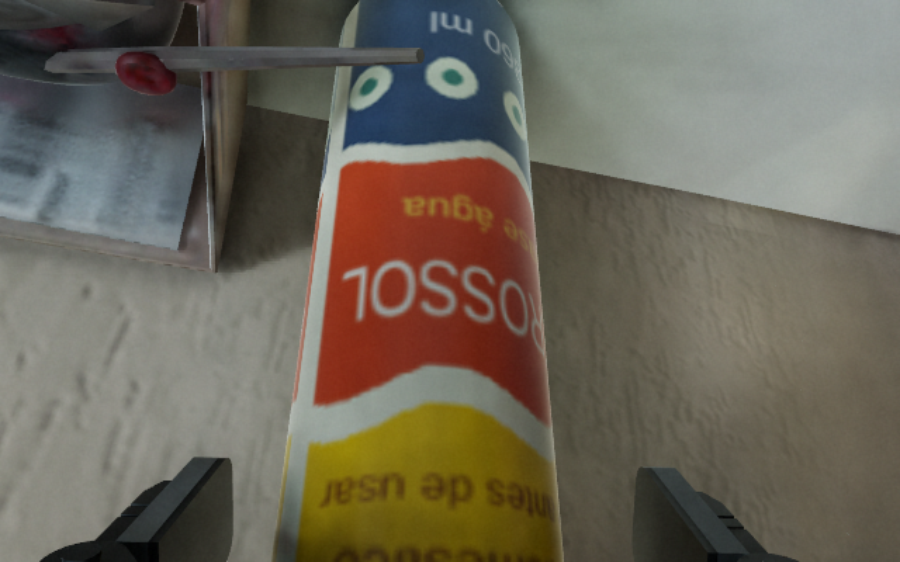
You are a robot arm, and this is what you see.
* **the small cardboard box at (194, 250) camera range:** 20.5 centimetres.
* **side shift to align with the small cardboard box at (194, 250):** Left 7.3 centimetres.
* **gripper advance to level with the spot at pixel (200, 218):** 7.2 centimetres.
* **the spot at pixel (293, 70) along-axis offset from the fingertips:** 9.5 centimetres.
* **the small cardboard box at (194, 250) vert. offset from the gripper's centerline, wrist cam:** Up 4.8 centimetres.
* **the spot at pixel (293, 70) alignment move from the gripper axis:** Left 4.8 centimetres, then up 10.7 centimetres.
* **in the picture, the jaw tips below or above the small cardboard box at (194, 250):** Below.
